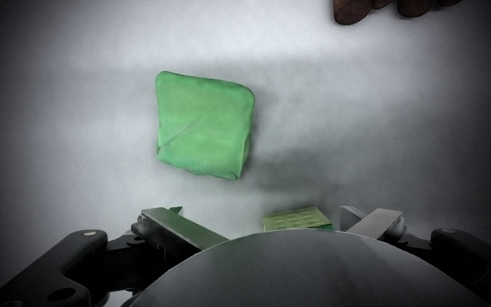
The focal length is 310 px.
With the gripper as reference, the green triangular wedge sits to the left.
Relative to where the jaws point in the wrist view, the green triangular wedge is 62 mm up.
In the tool frame, the up-or-down offset from the tool line to the point at (88,102) is 76 mm up.
The forward distance from the fingertips along the approach axis to the green triangular wedge is 66 mm.
The distance between the camera and the point at (88,102) comes out to 299 mm.
The displacement from the fingertips to the point at (248,67) in the end-effector frame is 7 mm left, 109 mm up and 122 mm forward.
The axial distance from the jaws to the point at (116,61) is 123 mm.
